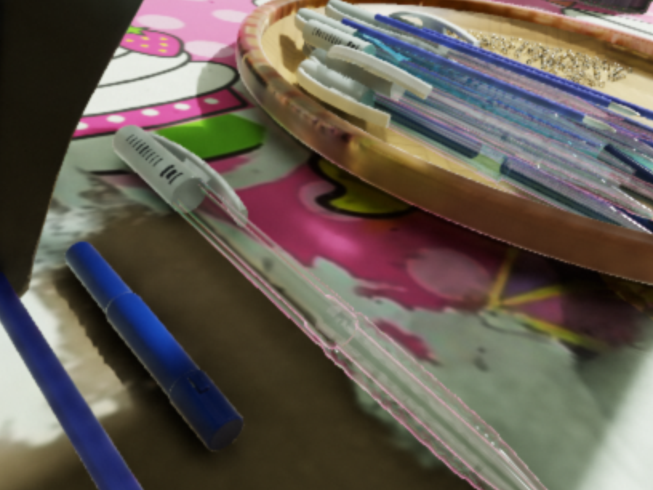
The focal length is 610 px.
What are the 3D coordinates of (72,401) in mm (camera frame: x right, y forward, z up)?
(-26, 63, -16)

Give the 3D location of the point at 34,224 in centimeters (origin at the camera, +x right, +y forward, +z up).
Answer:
(-3.6, 7.4, 0.3)

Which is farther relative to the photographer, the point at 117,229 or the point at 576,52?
the point at 576,52

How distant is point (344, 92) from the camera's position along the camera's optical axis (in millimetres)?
223

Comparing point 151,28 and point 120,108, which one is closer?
point 120,108

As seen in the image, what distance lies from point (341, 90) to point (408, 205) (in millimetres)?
66

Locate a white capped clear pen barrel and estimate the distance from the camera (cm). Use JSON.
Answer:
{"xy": [292, 285], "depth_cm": 12.6}

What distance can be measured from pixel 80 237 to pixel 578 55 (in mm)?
312

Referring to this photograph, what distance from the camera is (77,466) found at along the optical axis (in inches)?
3.75

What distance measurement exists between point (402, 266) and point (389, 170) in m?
0.026

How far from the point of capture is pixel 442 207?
0.158 m

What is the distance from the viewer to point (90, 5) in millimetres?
53

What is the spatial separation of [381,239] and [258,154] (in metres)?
0.053

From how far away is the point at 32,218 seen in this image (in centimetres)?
7.3

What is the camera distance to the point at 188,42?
269 mm

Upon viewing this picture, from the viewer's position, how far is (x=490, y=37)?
1.158 ft

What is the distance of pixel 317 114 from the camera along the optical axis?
176 millimetres

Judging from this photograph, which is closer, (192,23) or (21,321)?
(21,321)
